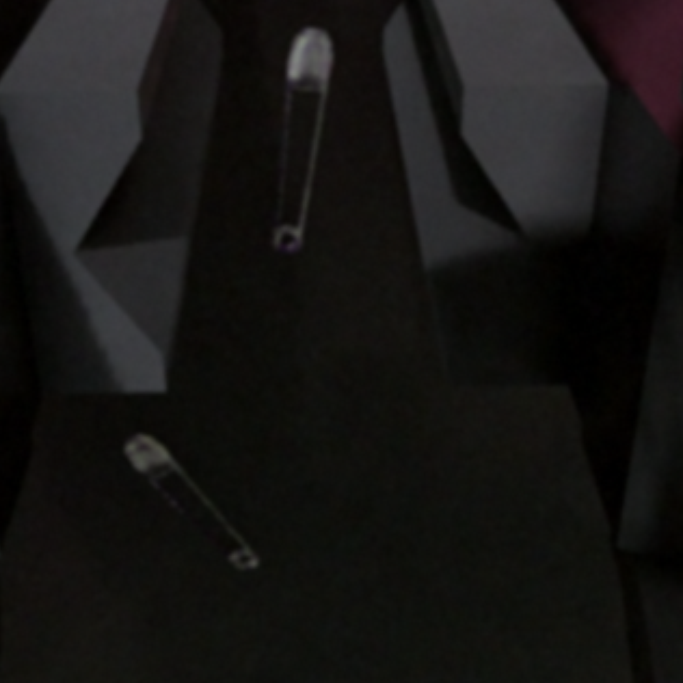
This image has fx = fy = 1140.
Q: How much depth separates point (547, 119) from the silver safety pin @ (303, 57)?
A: It's 2.9 in deeper.
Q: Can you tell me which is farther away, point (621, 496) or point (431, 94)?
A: Point (431, 94) is further away.
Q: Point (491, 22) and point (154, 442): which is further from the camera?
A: Point (154, 442) lies farther out.
